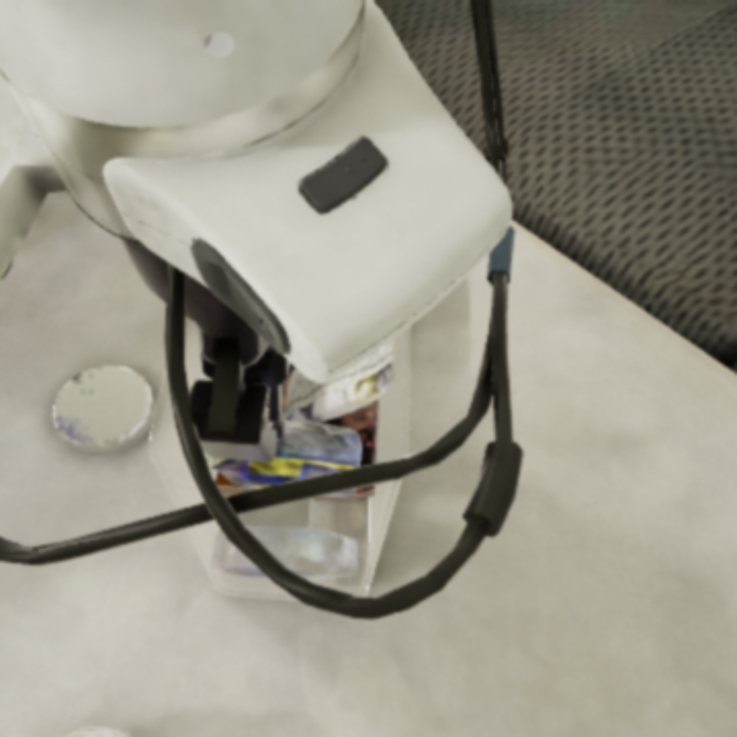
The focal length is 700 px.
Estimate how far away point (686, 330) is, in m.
0.60
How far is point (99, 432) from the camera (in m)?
0.44
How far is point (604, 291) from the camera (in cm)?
52.8
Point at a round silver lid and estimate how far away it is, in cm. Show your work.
Position in the image: (119, 412)
Edge pixels: (57, 433), (149, 388)
Apparent size = √((149 - 57)² + (433 - 388)²) = 102 px
True size ≈ 6.3 cm
Depth = focal length · true size / apparent size = 700 · 6.3 / 102 = 43.2 cm
